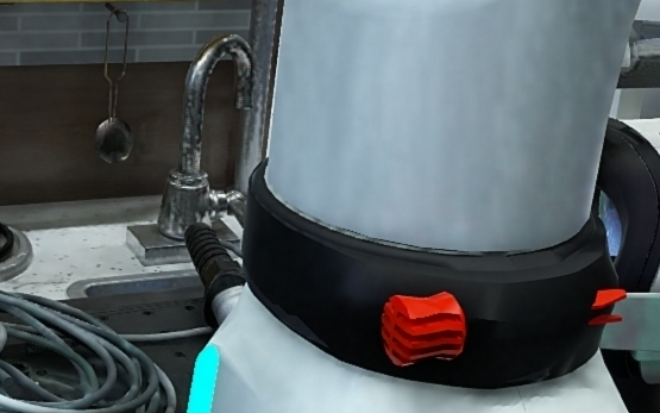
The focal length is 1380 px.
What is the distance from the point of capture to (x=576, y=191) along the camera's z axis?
0.435 meters

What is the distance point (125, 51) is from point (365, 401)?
34.23 inches

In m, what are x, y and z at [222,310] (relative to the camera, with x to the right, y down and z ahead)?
(-0.056, 0.055, 0.732)

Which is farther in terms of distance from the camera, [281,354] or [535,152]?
[281,354]

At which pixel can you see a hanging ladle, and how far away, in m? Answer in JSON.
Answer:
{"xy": [107, 137], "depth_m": 1.264}

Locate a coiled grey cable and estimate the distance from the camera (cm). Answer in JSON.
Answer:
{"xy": [27, 304], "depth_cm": 68.8}

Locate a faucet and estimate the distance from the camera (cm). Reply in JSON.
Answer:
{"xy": [234, 41], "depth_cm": 121.8}

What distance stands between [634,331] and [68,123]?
79.7cm

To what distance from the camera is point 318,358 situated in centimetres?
43.5

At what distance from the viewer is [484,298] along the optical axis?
409 millimetres

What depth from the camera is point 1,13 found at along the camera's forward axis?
3.966 feet

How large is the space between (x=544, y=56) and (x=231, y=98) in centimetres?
98.3

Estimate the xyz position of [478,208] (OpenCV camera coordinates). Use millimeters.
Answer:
(45, 1, 416)

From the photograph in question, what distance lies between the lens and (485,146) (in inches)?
16.09

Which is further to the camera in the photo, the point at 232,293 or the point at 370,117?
the point at 232,293

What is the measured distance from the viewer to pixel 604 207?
0.760m

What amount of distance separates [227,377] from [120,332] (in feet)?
1.004

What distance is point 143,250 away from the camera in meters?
1.208

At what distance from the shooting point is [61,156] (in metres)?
1.313

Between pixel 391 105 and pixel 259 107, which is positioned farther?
pixel 259 107
